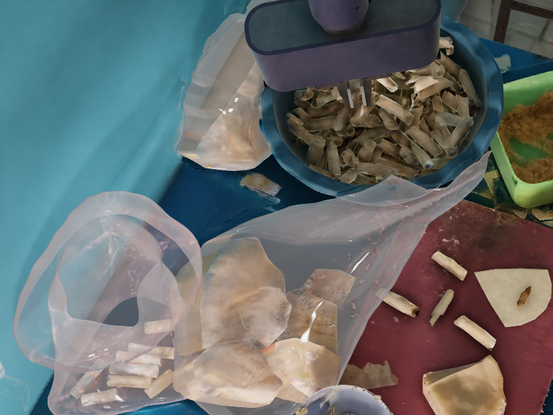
Question: the camera and the rolled pastry at (432, 150) more than 60 cm apart?
Answer: Yes

Question: What is the distance between pixel (511, 171) and the green rectangular container at (540, 194), measured point to point? Use a full sentence.
Answer: The distance of pixel (511, 171) from the green rectangular container at (540, 194) is about 4.3 cm.

Question: Measure the rolled pastry at (432, 150) to pixel (482, 112), straight line. Use a full sentence.
Answer: The segment joining the rolled pastry at (432, 150) and pixel (482, 112) has a length of 6.4 cm.

Question: What's the depth to pixel (482, 112)? Use a full sentence.
Answer: Measured from the camera, pixel (482, 112) is 107.9 cm away.

Question: Tell me the distance from the viewpoint to the green rectangular container at (540, 194). Use a full sentence.
Answer: Relative to the camera, the green rectangular container at (540, 194) sits at a depth of 106.6 cm.

Question: Would you say pixel (511, 171) lies more than 200 cm from where the camera is?
Answer: No

